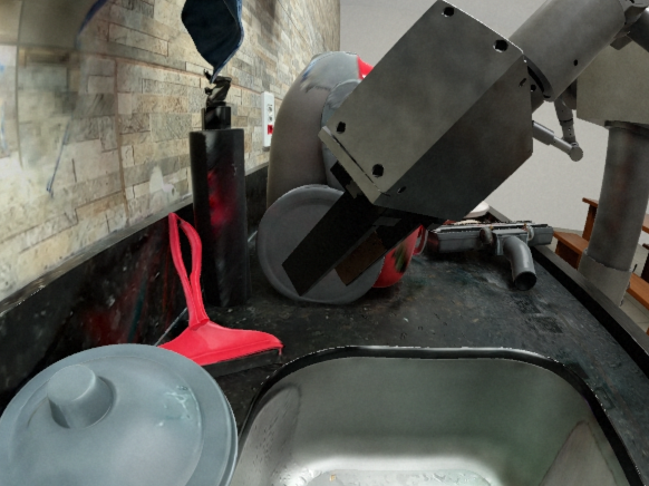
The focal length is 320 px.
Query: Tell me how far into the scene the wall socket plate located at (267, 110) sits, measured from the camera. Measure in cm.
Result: 68.0 cm
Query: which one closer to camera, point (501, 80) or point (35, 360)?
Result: point (501, 80)
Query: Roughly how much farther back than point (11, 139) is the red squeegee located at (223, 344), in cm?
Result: 14.9 cm
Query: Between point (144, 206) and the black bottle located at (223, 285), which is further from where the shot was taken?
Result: the black bottle located at (223, 285)
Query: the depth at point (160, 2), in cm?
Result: 24.8 cm
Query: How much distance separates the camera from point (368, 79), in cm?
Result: 11.8 cm
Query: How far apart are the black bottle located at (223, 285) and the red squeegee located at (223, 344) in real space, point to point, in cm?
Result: 8.8 cm
